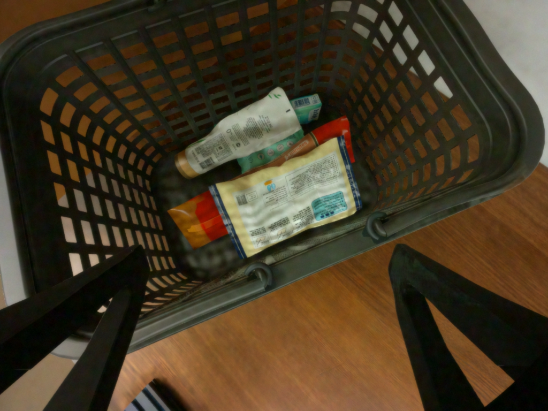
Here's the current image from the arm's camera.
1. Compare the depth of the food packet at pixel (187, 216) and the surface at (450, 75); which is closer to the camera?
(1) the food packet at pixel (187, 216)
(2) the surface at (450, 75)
2
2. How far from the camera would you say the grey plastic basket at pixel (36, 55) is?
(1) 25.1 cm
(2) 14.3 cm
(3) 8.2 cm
1
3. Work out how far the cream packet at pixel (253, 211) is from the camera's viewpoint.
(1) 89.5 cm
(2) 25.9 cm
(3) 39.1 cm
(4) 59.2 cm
3
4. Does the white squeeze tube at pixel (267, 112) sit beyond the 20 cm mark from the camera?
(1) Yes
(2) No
1
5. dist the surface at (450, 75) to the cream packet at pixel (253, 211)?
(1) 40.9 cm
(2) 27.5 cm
2
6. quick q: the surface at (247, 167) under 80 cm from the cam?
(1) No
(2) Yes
2
